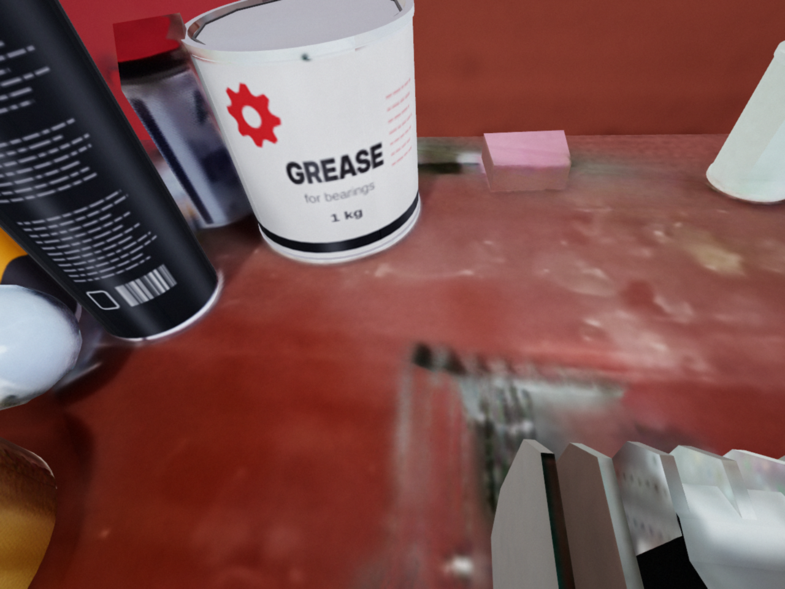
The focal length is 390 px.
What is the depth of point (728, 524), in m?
0.064
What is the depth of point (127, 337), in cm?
21.4
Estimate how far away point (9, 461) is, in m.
0.150
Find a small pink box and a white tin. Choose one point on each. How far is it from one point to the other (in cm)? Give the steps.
Small pink box: at (505, 151), depth ≈ 28.4 cm
White tin: at (330, 206), depth ≈ 21.7 cm
Difference across the image ≈ 12.8 cm
Depth difference = 28.4 − 21.7 = 6.7 cm
Distance = √(difference across the image² + depth difference²) = √(12.8² + 6.7²) = 14.4 cm
